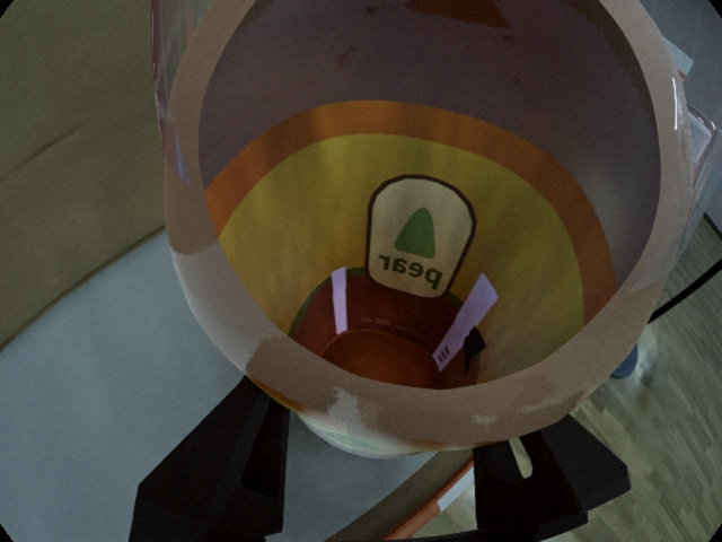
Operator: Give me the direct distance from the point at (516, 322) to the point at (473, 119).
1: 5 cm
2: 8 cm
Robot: 1
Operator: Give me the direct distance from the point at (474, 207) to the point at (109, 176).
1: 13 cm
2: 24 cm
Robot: 2
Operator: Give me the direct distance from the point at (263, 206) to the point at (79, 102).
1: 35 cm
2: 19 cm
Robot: 2
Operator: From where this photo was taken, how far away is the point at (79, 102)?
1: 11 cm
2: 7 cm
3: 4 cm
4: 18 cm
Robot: 1
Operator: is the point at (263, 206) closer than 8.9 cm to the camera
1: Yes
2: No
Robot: 1
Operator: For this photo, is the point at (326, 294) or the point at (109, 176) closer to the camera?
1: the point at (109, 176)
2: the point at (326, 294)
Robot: 2
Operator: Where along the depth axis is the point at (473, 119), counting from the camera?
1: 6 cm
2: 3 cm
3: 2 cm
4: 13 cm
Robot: 1
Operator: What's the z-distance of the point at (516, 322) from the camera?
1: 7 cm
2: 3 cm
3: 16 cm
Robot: 1
